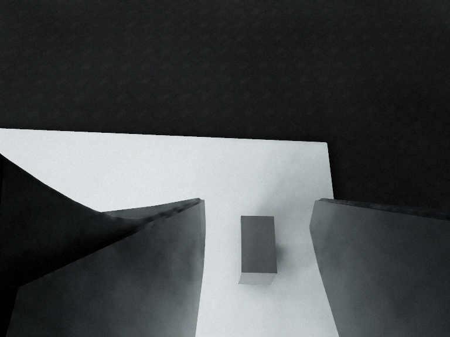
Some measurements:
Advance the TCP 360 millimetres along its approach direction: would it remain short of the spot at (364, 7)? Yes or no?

no

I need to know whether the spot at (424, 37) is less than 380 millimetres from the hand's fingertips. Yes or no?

yes

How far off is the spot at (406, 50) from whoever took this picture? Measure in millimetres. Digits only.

229

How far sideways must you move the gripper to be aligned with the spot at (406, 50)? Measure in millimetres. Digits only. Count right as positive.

103

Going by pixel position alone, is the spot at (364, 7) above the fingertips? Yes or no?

yes

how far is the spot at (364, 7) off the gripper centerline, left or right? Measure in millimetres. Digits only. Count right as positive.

85

